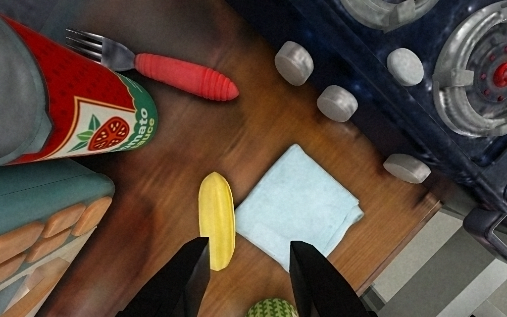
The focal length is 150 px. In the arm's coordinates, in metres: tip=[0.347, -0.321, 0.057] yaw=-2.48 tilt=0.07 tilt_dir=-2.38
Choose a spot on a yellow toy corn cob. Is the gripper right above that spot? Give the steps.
Yellow toy corn cob: at (212, 198)
Where the gripper would land: (246, 207)
Error right in the image ~ -0.027 m
Error up in the image ~ 0.020 m
Image right, in the arm's axes = (cos(yaw), sin(yaw)) = (cos(-2.48), sin(-2.48)) = (-0.789, -0.614)
Image up, in the arm's axes = (-sin(yaw), cos(yaw)) = (0.614, -0.789)
Move = error right * image right + error up * image up = -0.027 * (-0.789, -0.614) + 0.020 * (0.614, -0.789) = (0.034, 0.001) m
New position = tip + move = (0.347, -0.321) + (0.034, 0.001) = (0.381, -0.320) m
Distance to move = sqrt(0.034**2 + 0.001**2) = 0.034 m
Lined up (within 0.02 m)? 0.034 >= 0.02, so no
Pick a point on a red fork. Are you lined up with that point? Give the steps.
Red fork: at (213, 85)
Where the gripper would land: (246, 207)
Error right in the image ~ -0.025 m
Error up in the image ~ 0.107 m
Image right, in the arm's axes = (cos(yaw), sin(yaw)) = (cos(-2.48), sin(-2.48)) = (-0.789, -0.614)
Image up, in the arm's axes = (-sin(yaw), cos(yaw)) = (0.614, -0.789)
Move = error right * image right + error up * image up = -0.025 * (-0.789, -0.614) + 0.107 * (0.614, -0.789) = (0.085, -0.069) m
New position = tip + move = (0.347, -0.321) + (0.085, -0.069) = (0.432, -0.390) m
Distance to move = sqrt(0.085**2 + (-0.069)**2) = 0.109 m
Lined up (within 0.02 m)? 0.109 >= 0.02, so no
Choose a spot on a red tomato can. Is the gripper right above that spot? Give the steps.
Red tomato can: at (115, 110)
Where the gripper would land: (246, 207)
Error right in the image ~ -0.078 m
Error up in the image ~ 0.084 m
Image right, in the arm's axes = (cos(yaw), sin(yaw)) = (cos(-2.48), sin(-2.48)) = (-0.789, -0.614)
Image up, in the arm's axes = (-sin(yaw), cos(yaw)) = (0.614, -0.789)
Move = error right * image right + error up * image up = -0.078 * (-0.789, -0.614) + 0.084 * (0.614, -0.789) = (0.113, -0.018) m
New position = tip + move = (0.347, -0.321) + (0.113, -0.018) = (0.460, -0.339) m
Distance to move = sqrt(0.113**2 + (-0.018)**2) = 0.114 m
Lined up (within 0.02 m)? 0.114 >= 0.02, so no
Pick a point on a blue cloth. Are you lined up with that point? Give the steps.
Blue cloth: at (322, 201)
Where the gripper would land: (246, 207)
Error right in the image ~ 0.076 m
Error up in the image ~ 0.004 m
Image right, in the arm's axes = (cos(yaw), sin(yaw)) = (cos(-2.48), sin(-2.48)) = (-0.789, -0.614)
Image up, in the arm's axes = (-sin(yaw), cos(yaw)) = (0.614, -0.789)
Move = error right * image right + error up * image up = 0.076 * (-0.789, -0.614) + 0.004 * (0.614, -0.789) = (-0.058, -0.050) m
New position = tip + move = (0.347, -0.321) + (-0.058, -0.050) = (0.289, -0.371) m
Distance to move = sqrt((-0.058)**2 + (-0.050)**2) = 0.077 m
Lined up (within 0.02 m)? 0.077 >= 0.02, so no
